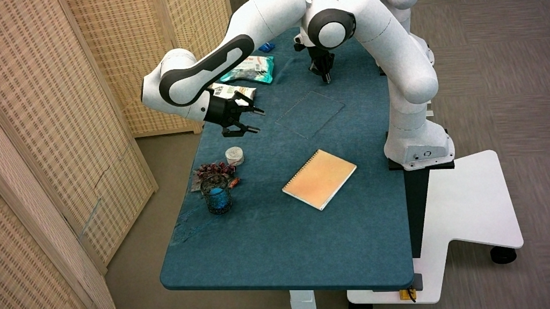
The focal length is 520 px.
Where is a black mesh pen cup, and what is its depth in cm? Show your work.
Location: (219, 211)
Edges: (211, 174), (223, 213)
Span in the image = sqrt((223 - 211)**2 + (213 - 174)**2) = 41 px
Physical span ~ 13.0 cm
Depth = focal length * physical span / span in the image = 520 * 13.0 / 41 = 164.9 cm
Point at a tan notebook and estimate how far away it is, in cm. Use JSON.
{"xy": [307, 185], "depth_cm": 168.3}
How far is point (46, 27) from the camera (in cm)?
189.9
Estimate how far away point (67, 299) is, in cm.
164.5
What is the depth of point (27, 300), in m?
1.470
